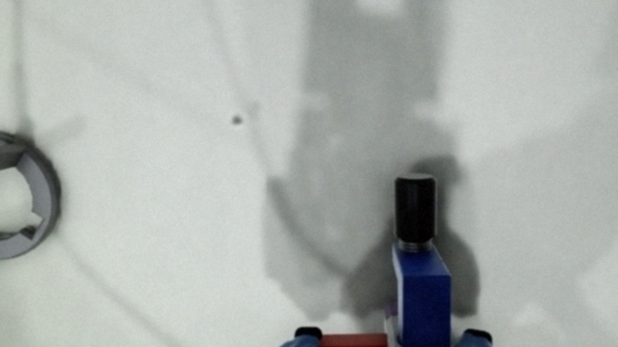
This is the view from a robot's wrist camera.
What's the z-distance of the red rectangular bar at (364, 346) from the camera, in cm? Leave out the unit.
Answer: 18.0
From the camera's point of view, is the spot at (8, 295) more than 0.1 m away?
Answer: yes
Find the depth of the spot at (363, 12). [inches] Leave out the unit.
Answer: 7.5
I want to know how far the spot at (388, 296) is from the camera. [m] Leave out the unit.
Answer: 0.211
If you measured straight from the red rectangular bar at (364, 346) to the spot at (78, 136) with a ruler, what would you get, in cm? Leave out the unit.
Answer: 13.8
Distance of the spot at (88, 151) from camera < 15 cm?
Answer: no
